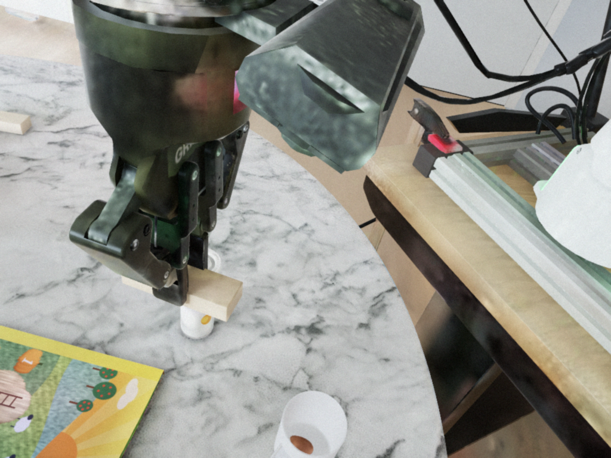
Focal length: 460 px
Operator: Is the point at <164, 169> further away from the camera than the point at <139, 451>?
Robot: Nope.
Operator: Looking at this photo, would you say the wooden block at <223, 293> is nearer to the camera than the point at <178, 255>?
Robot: Nope.
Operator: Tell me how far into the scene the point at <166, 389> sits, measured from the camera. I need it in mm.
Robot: 363mm.
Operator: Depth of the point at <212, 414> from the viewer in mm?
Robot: 355mm.
